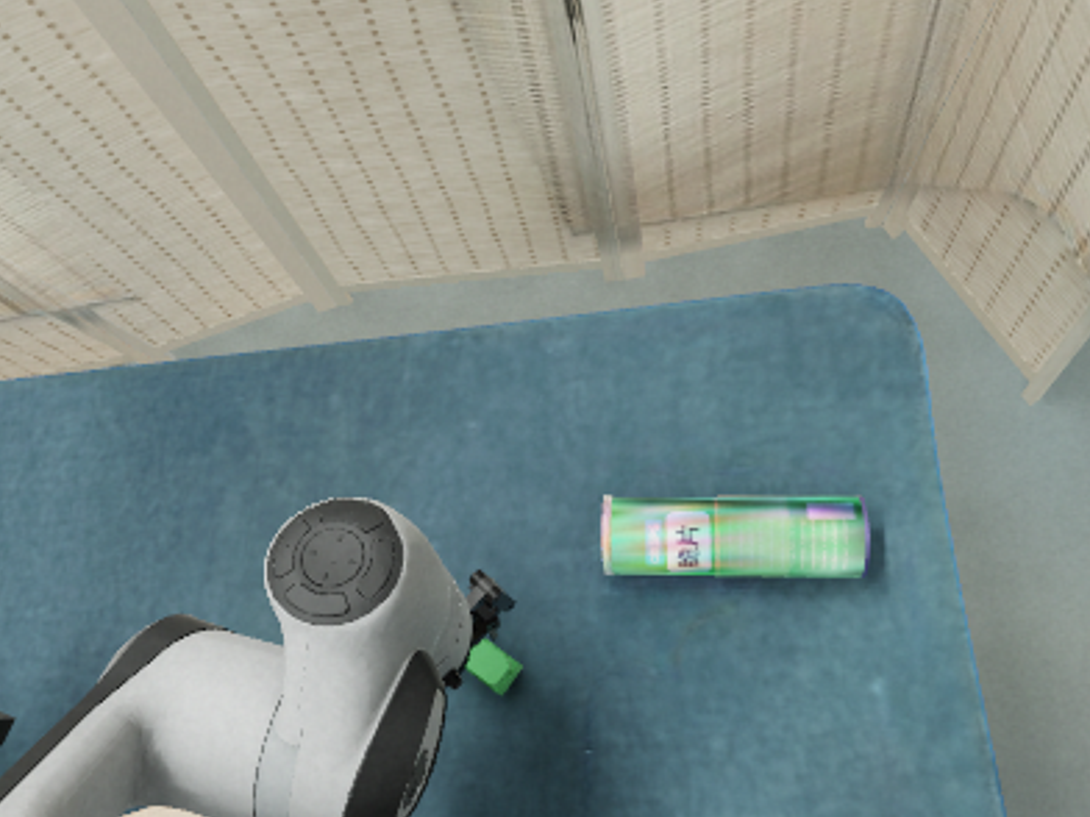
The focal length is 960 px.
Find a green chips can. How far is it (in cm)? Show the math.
Position in the image: (804, 526)
Endpoints: (612, 536), (869, 536)
Size in the image = 869 - 612 = 257 px
Real size: about 20.1 cm
Distance = focal length * real size / size in the image = 960 * 20.1 / 257 = 75.1 cm
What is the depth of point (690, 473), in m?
0.875
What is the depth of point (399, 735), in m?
0.475
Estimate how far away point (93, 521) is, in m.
1.017
